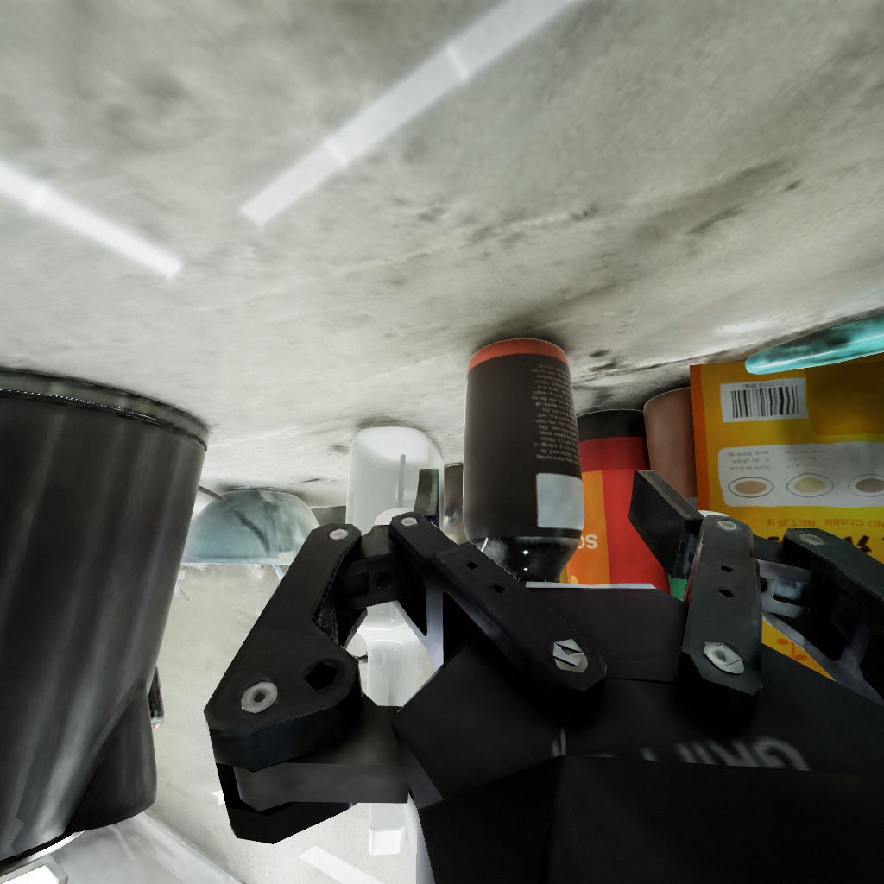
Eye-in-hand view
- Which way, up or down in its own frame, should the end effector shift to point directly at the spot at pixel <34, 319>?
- Up.
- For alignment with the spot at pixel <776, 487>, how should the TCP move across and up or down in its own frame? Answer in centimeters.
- Right 12.1 cm, then down 1.3 cm.
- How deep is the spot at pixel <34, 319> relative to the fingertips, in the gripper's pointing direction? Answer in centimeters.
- 2.7 cm.
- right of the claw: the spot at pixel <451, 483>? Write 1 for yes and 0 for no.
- 0
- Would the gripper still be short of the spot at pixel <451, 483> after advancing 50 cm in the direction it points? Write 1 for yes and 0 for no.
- 0
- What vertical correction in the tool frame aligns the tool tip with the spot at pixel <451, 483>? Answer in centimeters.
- Down 10.7 cm.
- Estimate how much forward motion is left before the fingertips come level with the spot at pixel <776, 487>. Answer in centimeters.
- 2.8 cm.
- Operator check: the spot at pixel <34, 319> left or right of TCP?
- Left.
